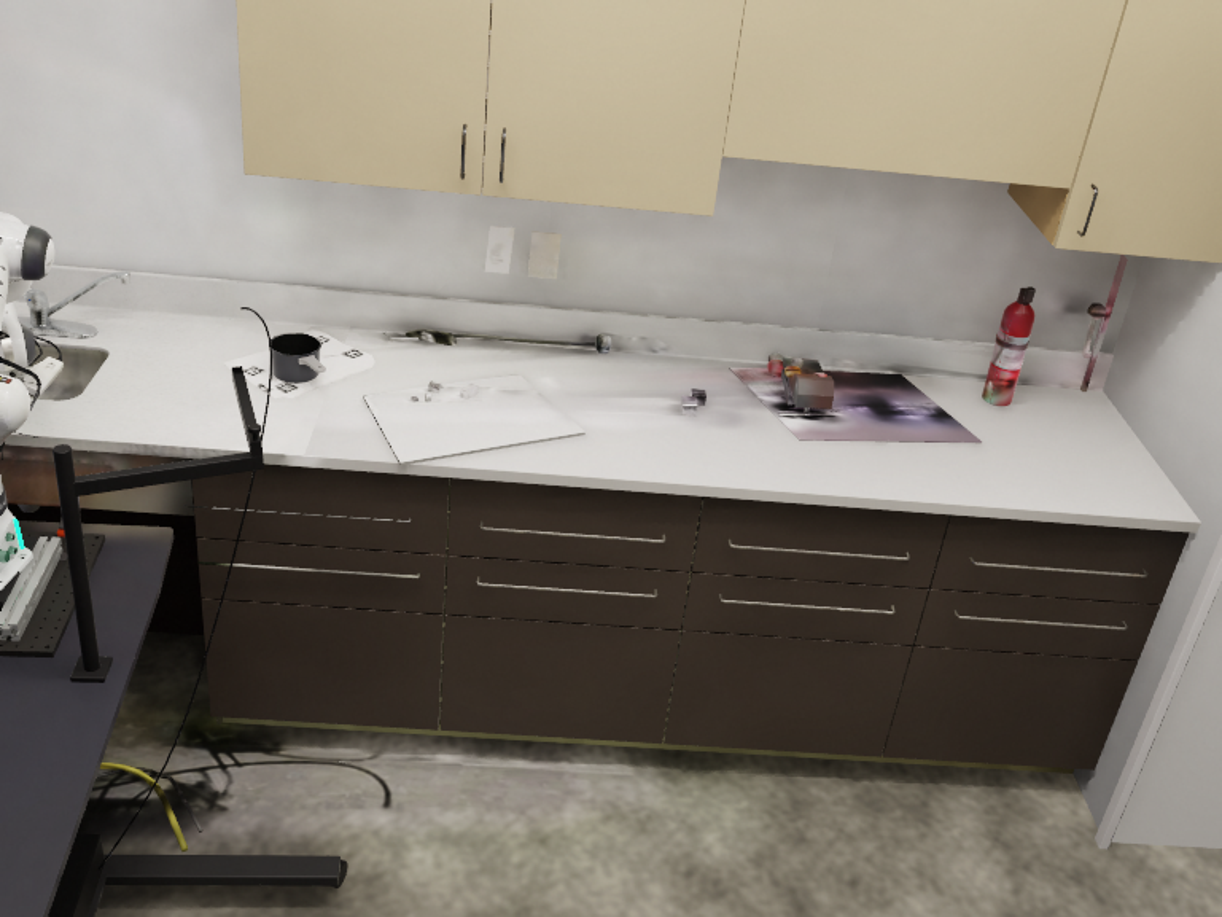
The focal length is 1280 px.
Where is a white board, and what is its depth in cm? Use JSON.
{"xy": [514, 421], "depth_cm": 286.4}
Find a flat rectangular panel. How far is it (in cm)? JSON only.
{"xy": [858, 405], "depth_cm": 311.1}
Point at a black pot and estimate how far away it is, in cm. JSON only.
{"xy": [288, 352], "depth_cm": 298.6}
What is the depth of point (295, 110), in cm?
258.0
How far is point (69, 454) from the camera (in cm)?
201.7
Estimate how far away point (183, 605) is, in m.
3.406
